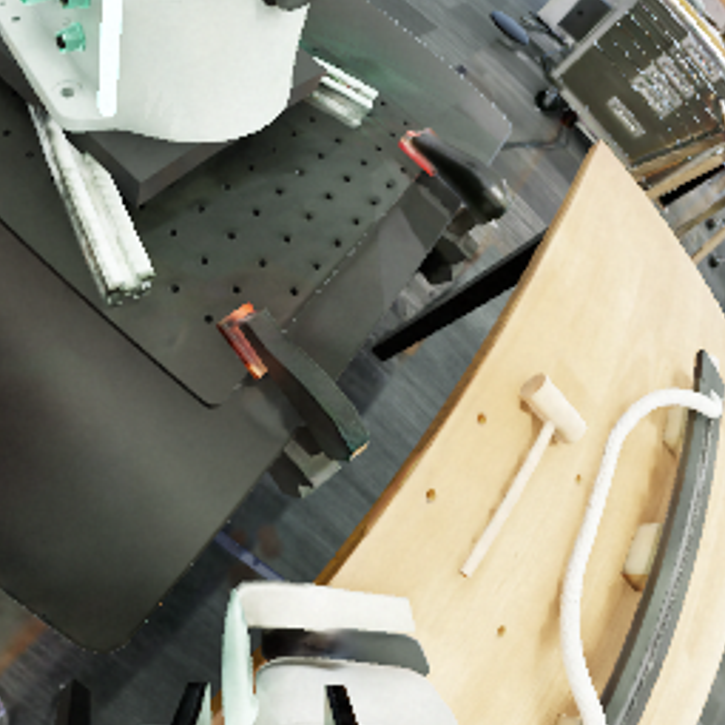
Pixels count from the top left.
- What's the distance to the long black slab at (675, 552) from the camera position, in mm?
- 419 millimeters
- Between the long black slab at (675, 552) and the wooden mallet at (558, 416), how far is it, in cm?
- 20 centimeters
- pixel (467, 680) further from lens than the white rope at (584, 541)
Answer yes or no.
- no
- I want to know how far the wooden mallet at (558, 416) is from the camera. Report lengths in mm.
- 420 millimeters
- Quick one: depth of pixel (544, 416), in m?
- 0.43 meters
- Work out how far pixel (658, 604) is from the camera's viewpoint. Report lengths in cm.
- 39 centimeters
